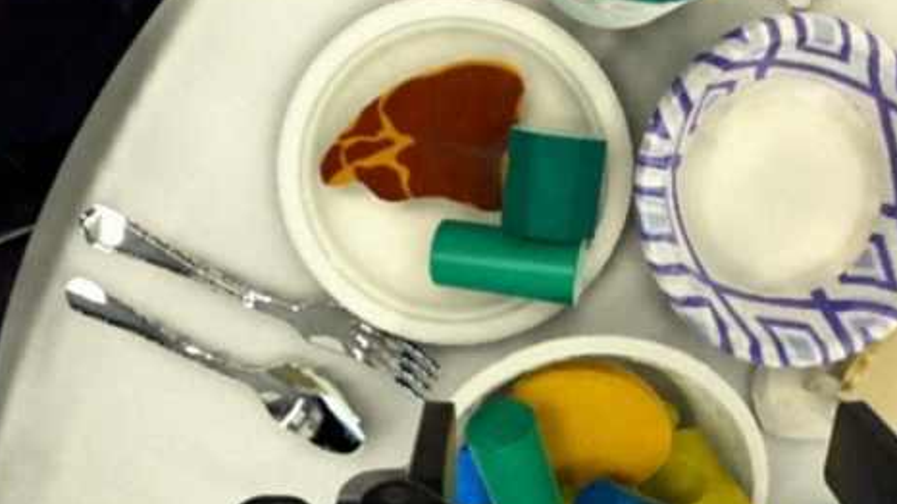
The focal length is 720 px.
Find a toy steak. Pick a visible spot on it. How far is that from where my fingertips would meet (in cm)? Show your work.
Where the fingertips would meet: at (644, 413), depth ≈ 17.1 cm
Toy steak: at (434, 112), depth ≈ 28.8 cm
Forward = object depth - fingertip depth = 28.8 - 17.1 = 11.7 cm
Right of the fingertips ≈ -6.8 cm
Down from the fingertips ≈ -10.7 cm
Total distance = sqrt(forward^2 + right^2 + down^2) = sqrt(11.7^2 + (-6.8)^2 + (-10.7)^2) = 17.3 cm
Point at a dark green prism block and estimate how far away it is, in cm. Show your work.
Location: (559, 181)
Edges: (546, 238), (559, 129)
Apparent size = sqrt((559 - 546)^2 + (238 - 129)^2) = 110 px
Physical size ≈ 4.4 cm
Distance = focal length * physical size / apparent size = 720 * 4.4 / 110 = 28.8 cm
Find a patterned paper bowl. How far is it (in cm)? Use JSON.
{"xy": [801, 135], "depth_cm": 30.5}
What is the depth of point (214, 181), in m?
0.311
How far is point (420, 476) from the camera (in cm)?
12.1
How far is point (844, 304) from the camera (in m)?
0.312
